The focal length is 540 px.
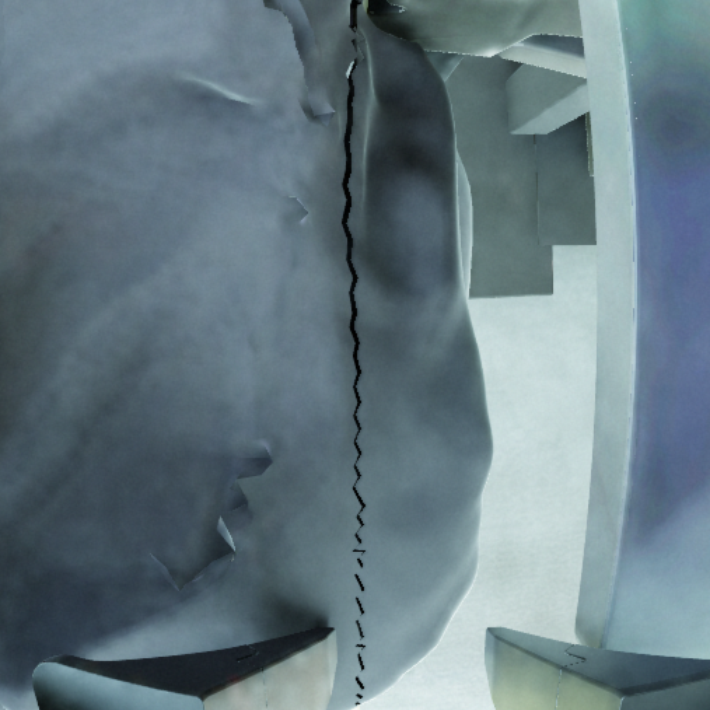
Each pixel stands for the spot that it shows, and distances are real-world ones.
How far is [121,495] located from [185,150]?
0.077 meters

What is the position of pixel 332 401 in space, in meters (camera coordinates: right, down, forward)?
(-0.005, 0.010, 0.119)

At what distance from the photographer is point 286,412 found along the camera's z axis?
0.118 meters

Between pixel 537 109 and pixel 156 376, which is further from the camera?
pixel 537 109

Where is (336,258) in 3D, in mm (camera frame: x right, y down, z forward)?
(-4, -21, 116)

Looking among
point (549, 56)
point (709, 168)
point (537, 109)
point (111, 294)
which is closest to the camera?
point (709, 168)

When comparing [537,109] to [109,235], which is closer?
[109,235]

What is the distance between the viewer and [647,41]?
0.246 feet

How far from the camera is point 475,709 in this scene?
100.4 centimetres

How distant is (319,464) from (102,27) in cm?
10.5

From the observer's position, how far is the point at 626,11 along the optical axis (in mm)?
74

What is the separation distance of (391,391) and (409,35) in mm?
105

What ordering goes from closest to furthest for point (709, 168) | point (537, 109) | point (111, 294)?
1. point (709, 168)
2. point (111, 294)
3. point (537, 109)

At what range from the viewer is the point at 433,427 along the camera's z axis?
5.48 inches

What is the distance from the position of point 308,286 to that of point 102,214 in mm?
50

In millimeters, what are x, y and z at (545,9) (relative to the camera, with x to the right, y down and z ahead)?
(46, -87, 110)

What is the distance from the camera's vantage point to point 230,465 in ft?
0.389

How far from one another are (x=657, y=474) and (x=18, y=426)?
0.446ft

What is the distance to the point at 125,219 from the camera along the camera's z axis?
0.110 m

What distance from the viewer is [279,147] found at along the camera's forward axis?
10.6 centimetres

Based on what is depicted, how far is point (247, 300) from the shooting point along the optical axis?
113mm

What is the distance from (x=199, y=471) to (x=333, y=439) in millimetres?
31

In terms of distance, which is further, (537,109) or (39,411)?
(537,109)
